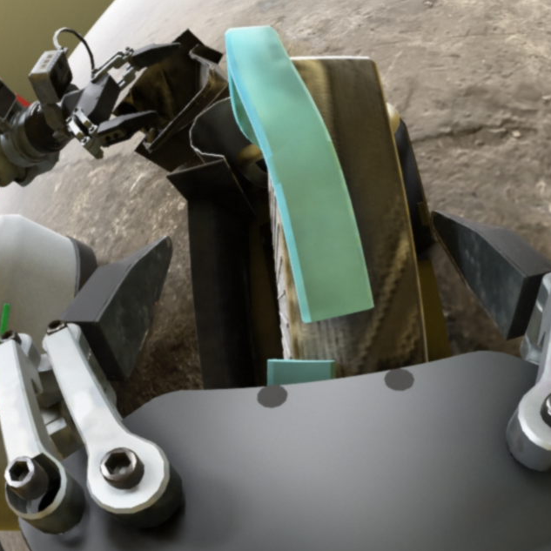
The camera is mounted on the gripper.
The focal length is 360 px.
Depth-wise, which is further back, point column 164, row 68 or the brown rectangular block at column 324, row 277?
point column 164, row 68

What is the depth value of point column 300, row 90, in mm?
97 millimeters

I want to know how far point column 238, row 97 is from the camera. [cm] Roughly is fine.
16 centimeters

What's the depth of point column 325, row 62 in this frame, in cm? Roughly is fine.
12 centimeters

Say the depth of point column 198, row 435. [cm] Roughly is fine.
5 centimeters

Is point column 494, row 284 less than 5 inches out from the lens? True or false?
true

